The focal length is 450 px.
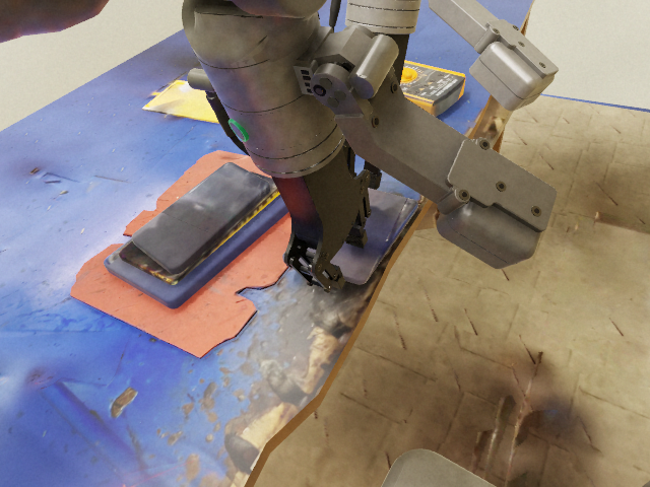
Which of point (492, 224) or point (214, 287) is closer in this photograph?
point (492, 224)

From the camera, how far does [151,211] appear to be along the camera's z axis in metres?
0.49

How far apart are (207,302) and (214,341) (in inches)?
1.67

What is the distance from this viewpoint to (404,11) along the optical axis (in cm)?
34.0

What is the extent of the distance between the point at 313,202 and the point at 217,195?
8.16 inches

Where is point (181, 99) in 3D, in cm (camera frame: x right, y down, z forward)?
(-22.1, -22.1, 67.7)

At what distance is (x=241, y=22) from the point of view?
0.558 ft

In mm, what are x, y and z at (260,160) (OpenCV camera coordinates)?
(-35, -44, 237)

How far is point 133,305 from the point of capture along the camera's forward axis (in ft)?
1.30

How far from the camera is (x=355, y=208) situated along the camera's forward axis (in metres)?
0.33

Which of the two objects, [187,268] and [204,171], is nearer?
[187,268]

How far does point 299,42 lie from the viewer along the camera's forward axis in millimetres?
181

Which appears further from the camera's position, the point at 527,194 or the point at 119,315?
the point at 119,315

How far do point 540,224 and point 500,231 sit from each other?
0.02 metres

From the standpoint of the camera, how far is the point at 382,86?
0.639ft

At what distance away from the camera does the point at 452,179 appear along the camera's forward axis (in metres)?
0.20

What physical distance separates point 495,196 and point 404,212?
0.714ft
